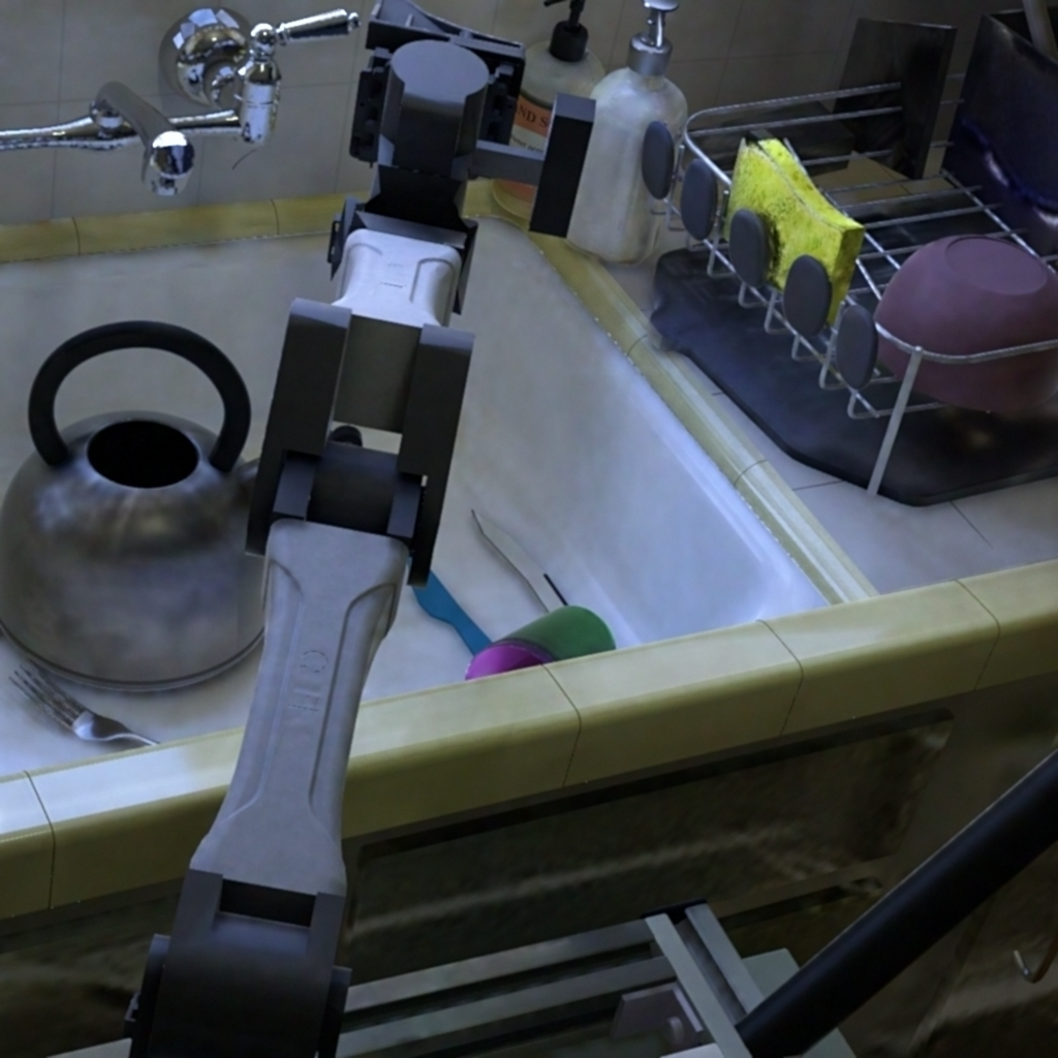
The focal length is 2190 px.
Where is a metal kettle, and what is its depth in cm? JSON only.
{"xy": [136, 615], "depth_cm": 141.0}
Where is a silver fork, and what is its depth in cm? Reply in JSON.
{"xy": [101, 727], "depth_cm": 141.7}
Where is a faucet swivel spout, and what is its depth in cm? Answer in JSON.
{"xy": [170, 154], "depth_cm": 125.5}
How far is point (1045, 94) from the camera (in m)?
1.62
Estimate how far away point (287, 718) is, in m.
0.95
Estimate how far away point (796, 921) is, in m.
1.52
